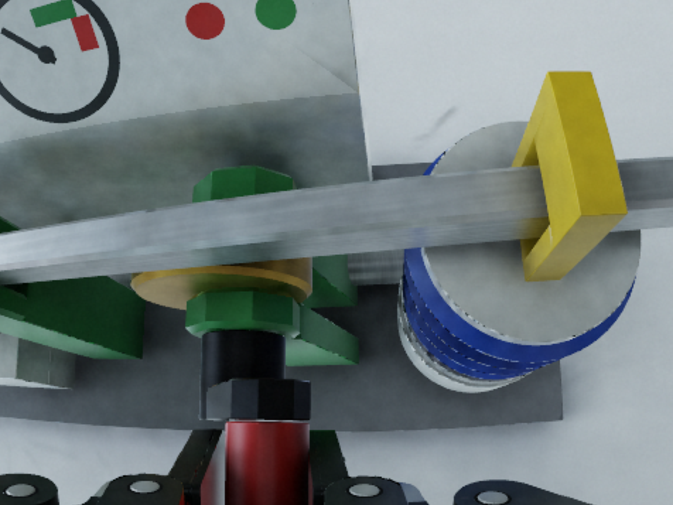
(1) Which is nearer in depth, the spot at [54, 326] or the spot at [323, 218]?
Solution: the spot at [323, 218]
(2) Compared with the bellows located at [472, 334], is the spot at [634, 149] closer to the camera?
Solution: Nope
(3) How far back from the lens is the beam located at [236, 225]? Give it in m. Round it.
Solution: I'd say 0.10 metres.
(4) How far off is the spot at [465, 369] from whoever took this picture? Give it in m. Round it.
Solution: That's 0.16 metres.
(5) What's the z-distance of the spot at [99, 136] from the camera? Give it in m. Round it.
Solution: I'd say 0.14 metres.
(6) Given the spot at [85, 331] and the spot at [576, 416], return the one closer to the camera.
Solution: the spot at [85, 331]
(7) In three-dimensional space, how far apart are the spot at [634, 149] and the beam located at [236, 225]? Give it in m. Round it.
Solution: About 0.21 metres, straight-line.
